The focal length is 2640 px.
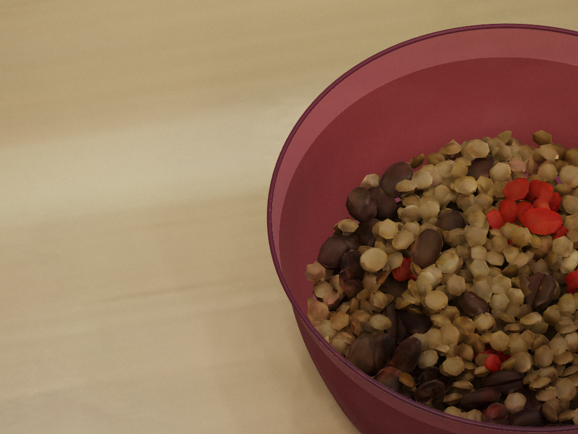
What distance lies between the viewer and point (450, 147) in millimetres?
663

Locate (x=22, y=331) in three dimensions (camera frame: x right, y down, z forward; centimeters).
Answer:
(-6.6, 2.8, 65.1)

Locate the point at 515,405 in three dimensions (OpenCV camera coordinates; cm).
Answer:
(5.3, 4.4, 62.0)

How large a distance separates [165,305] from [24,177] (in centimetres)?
5.5

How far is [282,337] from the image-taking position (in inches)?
25.62

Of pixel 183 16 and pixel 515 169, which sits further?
pixel 183 16

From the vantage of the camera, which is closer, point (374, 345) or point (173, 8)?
point (374, 345)

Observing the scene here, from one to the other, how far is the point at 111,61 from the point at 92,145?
2.9cm

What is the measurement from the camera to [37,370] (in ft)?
2.114

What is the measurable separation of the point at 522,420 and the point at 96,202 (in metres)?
0.129

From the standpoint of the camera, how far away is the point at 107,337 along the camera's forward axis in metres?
0.650

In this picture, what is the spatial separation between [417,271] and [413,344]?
2.3cm

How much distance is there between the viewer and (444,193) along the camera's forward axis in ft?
2.150

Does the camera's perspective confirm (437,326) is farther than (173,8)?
No

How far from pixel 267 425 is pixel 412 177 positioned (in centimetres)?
7.3

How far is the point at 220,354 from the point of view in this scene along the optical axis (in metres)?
0.648

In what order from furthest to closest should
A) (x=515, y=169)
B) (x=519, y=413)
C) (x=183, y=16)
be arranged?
(x=183, y=16)
(x=515, y=169)
(x=519, y=413)

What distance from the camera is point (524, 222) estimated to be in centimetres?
64.6

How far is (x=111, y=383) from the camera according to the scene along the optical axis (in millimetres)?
642

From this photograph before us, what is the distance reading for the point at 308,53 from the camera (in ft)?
2.316

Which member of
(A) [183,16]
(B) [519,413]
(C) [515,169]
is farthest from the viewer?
(A) [183,16]

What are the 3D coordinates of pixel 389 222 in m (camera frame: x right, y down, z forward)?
(0.025, 0.001, 0.645)
